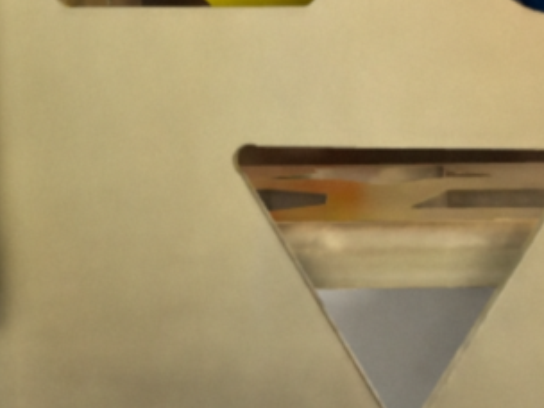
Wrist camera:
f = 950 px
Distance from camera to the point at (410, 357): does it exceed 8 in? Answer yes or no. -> yes
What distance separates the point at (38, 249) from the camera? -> about 5.4 in
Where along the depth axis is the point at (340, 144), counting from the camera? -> about 5.2 in
